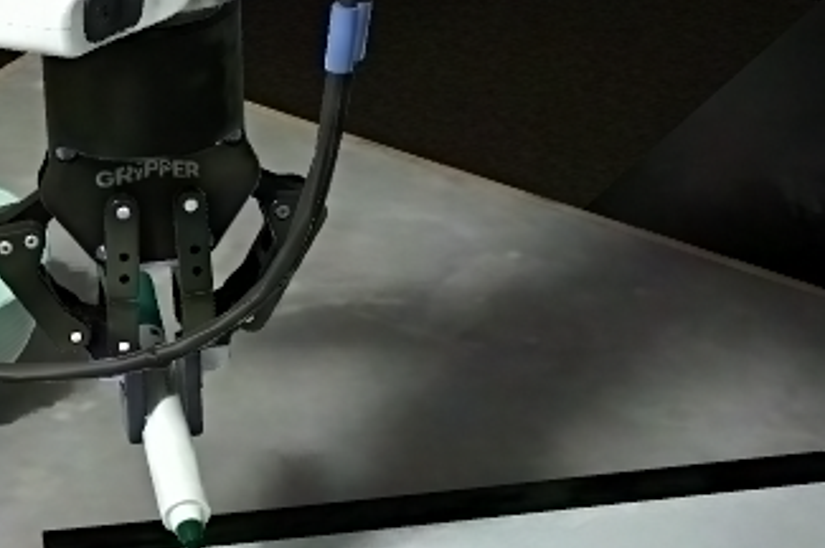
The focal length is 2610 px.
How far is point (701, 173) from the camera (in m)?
1.480
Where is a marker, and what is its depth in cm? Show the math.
Pixel: (173, 483)
Endpoints: (150, 468), (197, 457)
Span in the image = sqrt((197 - 150)^2 + (468 - 457)^2) = 48 px
Physical span: about 1.9 cm
Distance from the camera = focal length * physical span / span in the image = 2610 * 1.9 / 48 = 103.3 cm
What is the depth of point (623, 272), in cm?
134.2
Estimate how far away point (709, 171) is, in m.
1.483
